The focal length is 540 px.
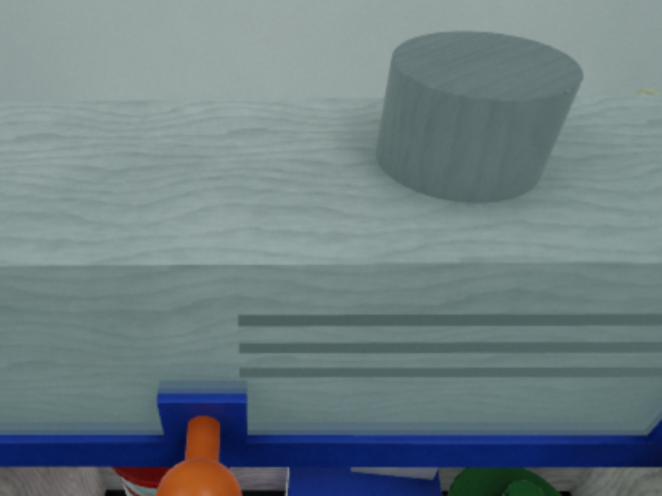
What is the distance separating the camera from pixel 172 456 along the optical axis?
0.491 feet

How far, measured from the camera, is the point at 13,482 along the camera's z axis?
19.2 cm

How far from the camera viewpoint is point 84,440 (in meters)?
0.142

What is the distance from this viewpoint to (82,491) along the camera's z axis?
27.7 centimetres

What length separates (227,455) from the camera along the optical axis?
152mm

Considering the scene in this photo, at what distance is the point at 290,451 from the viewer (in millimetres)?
154

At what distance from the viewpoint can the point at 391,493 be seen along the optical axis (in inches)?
9.44

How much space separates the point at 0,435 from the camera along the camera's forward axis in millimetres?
139
